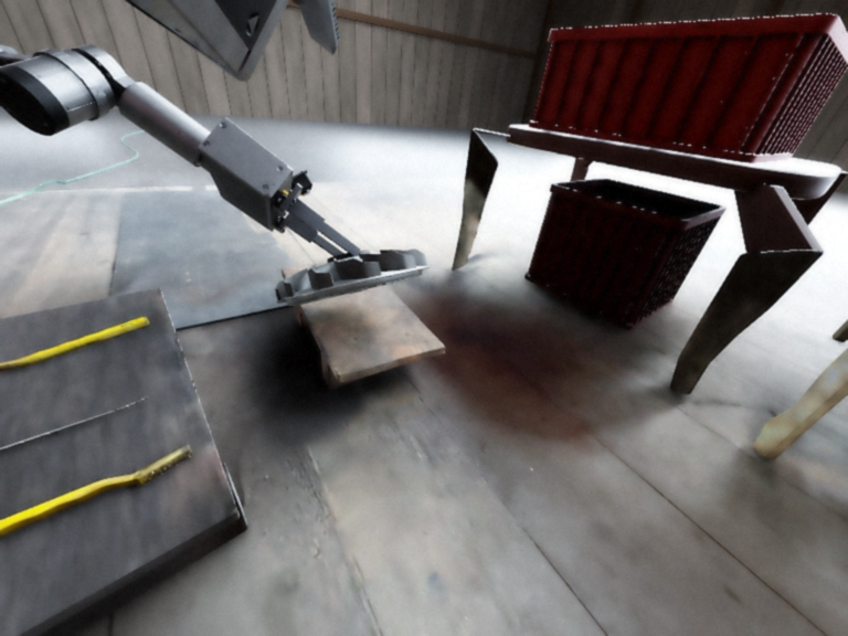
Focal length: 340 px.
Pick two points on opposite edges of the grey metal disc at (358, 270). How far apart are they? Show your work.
Actual size: about 20.3 cm
Edges: (275, 291), (424, 254)
Size in the image = sqrt((424 - 275)^2 + (291 - 254)^2) = 154 px
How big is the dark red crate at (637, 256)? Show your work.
Actual size: about 36.2 cm
Edges: (539, 229), (688, 271)
Size in the image = sqrt((688 - 539)^2 + (271 - 229)^2) = 155 px
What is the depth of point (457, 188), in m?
1.79
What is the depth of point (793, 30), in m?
0.44
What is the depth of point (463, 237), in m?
0.88
